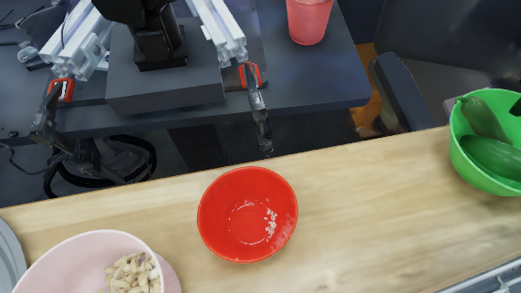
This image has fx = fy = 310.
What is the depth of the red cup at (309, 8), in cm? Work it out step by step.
Actual size ≈ 6.7 cm
Edge pixels: (286, 1), (329, 14)
Apparent size = √((329 − 286)² + (14 − 1)²) = 45 px
Depth = focal length × actual size / apparent size = 310 × 6.7 / 45 = 46.2 cm
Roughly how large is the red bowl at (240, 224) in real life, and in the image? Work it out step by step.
Actual size ≈ 11.0 cm
Edge pixels: (211, 250), (283, 178)
Apparent size = √((283 − 211)² + (250 − 178)²) = 102 px
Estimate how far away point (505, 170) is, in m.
0.39
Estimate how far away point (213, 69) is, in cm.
40.4
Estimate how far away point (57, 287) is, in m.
0.30
